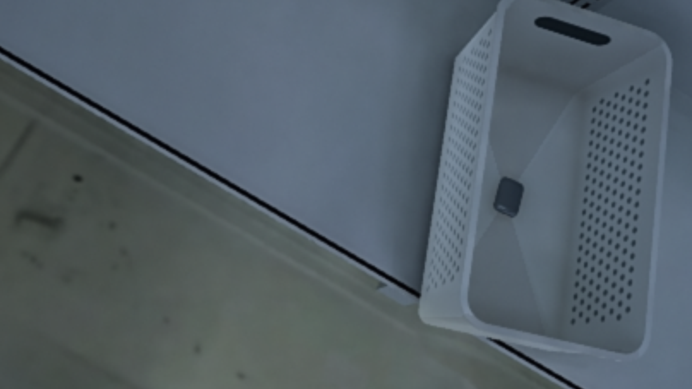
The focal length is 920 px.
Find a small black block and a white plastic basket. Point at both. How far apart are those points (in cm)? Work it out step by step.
Small black block: at (509, 187), depth ≈ 74.0 cm
White plastic basket: at (531, 278), depth ≈ 73.9 cm
Difference across the image ≈ 7.5 cm
Depth difference = 74.0 - 73.9 = 0.1 cm
Straight-line distance = sqrt(difference across the image^2 + depth difference^2) = sqrt(7.5^2 + 0.1^2) = 7.5 cm
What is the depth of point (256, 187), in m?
0.685
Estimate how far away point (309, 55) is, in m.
0.721
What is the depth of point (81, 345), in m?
0.732
